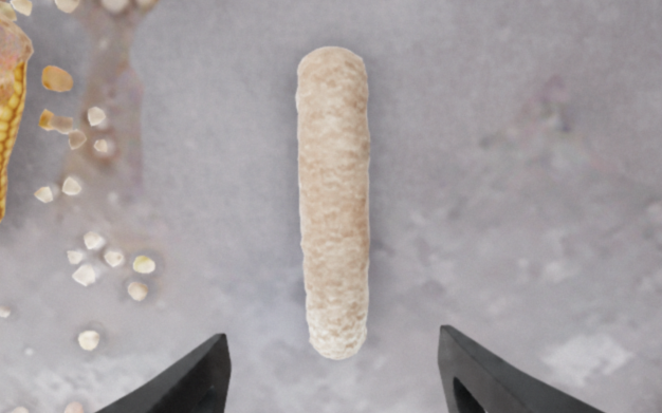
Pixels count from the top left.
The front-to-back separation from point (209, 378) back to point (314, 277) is 1.5 inches.
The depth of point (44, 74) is 5.5 inches.
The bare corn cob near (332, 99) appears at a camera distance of 4.8 inches.
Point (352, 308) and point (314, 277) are 0.7 inches apart.
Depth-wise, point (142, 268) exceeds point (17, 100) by 0.8 inches.
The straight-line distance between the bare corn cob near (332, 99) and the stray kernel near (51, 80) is 4.1 inches.
